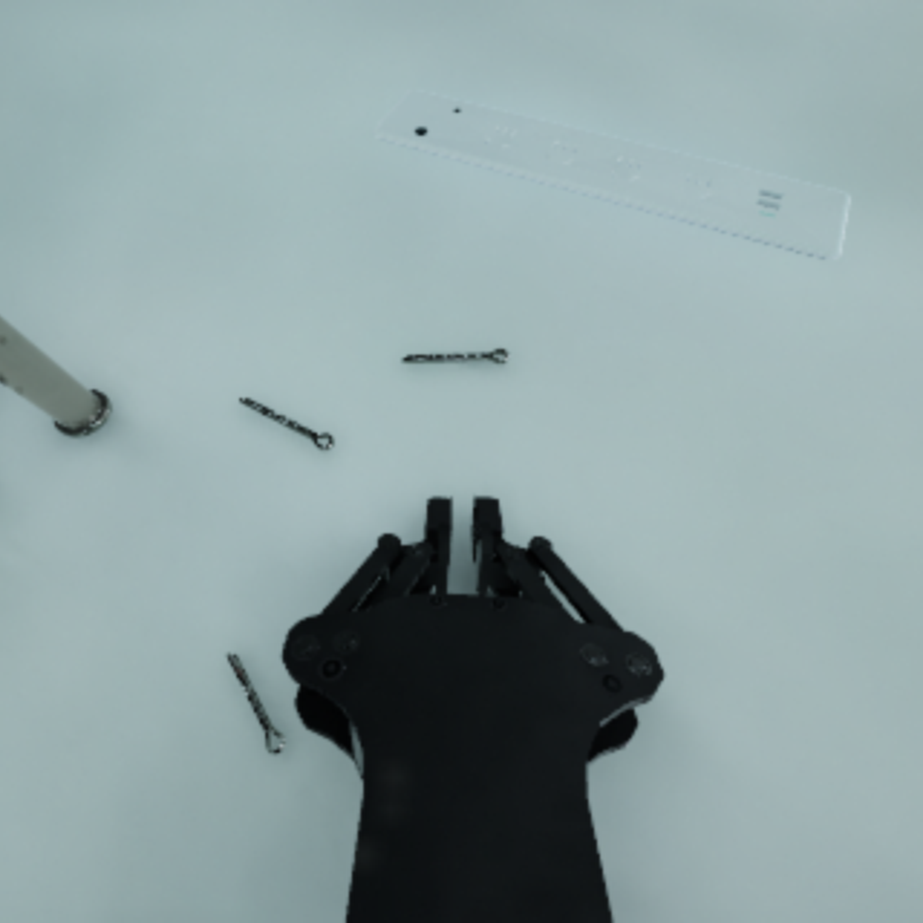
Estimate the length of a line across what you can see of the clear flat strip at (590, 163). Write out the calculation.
Real size ≈ 28.9 cm
Opposite edges: (386, 113), (844, 227)
Apparent size = √((844 - 386)² + (227 - 113)²) = 472 px
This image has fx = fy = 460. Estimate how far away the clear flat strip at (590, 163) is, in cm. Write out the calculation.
Distance = focal length · real size / apparent size = 460 · 28.9 / 472 = 28.2 cm
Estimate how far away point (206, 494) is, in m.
0.203
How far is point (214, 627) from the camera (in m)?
0.179
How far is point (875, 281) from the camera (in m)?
0.245
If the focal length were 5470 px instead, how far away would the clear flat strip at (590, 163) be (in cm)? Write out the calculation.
Distance = focal length · real size / apparent size = 5470 · 28.9 / 472 = 334.9 cm
